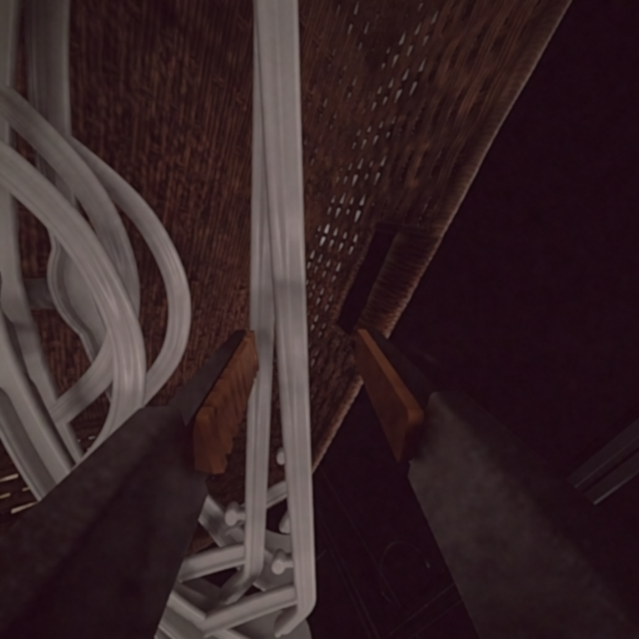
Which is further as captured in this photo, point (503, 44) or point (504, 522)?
point (503, 44)

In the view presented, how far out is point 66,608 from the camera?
0.054ft

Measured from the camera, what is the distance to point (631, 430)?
0.950 ft

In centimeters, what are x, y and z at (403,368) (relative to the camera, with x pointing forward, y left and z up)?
(4.9, -2.1, -1.2)

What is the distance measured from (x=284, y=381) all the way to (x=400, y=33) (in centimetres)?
24.3

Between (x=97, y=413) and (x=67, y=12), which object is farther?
(x=97, y=413)

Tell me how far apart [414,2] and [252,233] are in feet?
0.67

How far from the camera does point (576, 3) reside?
1.721 ft

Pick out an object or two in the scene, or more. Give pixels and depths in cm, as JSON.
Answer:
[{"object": "plastic hanger", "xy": [277, 622], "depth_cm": 10.4}]

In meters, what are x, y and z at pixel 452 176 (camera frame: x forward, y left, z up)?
(0.104, -0.071, 0.076)

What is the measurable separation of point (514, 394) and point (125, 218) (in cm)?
91.0

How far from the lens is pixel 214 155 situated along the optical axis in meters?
0.12

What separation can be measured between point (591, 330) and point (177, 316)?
86.6 centimetres

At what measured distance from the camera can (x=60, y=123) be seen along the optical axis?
75mm

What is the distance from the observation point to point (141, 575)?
0.94 inches

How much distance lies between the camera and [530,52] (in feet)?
0.26

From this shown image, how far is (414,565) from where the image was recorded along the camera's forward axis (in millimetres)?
783

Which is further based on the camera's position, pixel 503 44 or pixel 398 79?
pixel 398 79
